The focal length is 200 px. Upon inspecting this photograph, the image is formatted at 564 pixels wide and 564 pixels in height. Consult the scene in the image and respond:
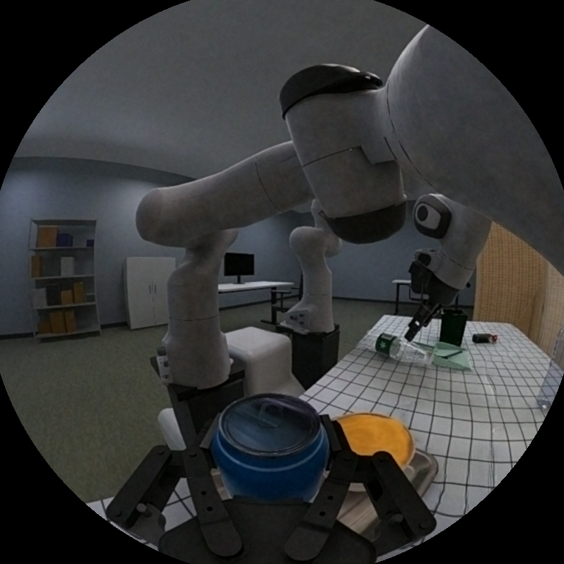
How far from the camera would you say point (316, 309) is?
28.57 inches

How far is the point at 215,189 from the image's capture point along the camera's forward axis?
0.932 ft

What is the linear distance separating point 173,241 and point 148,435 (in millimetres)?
1250

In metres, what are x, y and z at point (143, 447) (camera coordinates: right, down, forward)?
(-0.774, 0.926, 0.682)

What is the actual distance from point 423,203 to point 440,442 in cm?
42.5

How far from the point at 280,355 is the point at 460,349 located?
582mm

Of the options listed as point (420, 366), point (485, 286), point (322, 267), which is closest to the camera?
point (420, 366)

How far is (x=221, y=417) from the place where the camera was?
0.295 feet

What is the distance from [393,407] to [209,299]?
1.316ft

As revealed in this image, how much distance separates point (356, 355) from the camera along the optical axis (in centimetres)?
53.4

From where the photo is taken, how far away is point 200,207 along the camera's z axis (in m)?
0.291

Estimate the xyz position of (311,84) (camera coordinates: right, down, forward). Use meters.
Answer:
(0.026, -0.178, 0.121)

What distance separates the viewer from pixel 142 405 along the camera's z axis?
41.69 inches

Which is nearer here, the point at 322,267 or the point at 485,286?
the point at 322,267

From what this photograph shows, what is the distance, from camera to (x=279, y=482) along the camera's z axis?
6.0 cm

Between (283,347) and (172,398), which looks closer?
(172,398)

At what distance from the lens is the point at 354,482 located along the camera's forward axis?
0.069 m
